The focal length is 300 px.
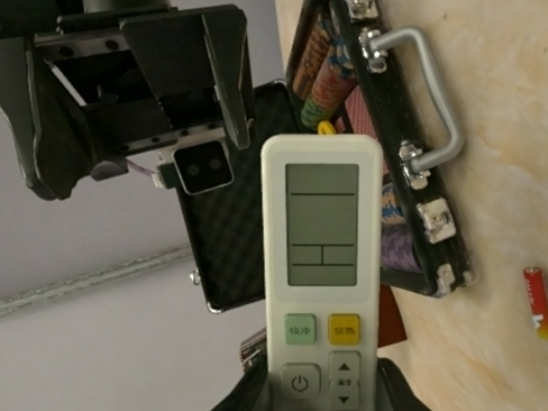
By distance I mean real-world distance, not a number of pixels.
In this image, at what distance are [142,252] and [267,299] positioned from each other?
801 millimetres

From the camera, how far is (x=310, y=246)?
0.09 metres

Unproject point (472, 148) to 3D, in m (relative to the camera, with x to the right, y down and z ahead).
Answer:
(0.138, -0.039, 0.183)

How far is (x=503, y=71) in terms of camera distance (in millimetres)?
144

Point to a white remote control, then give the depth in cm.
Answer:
(340,244), 9.0 cm

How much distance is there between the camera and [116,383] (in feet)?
2.06

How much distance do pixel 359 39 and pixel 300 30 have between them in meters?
0.13

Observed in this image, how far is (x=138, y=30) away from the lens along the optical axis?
16.4 centimetres

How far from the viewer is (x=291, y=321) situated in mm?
97

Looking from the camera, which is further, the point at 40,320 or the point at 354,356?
the point at 40,320

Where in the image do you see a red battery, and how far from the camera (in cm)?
[540, 323], 16.0 cm

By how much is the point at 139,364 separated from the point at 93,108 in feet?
1.90

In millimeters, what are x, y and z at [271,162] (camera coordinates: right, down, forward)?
(1, -13, 88)

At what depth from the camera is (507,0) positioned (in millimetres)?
131

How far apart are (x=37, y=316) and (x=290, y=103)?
2.388 ft

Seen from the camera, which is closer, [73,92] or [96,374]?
[73,92]

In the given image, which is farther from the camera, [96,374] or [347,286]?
[96,374]

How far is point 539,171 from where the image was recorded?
0.462 ft

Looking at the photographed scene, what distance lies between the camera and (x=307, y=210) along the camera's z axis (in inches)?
3.55
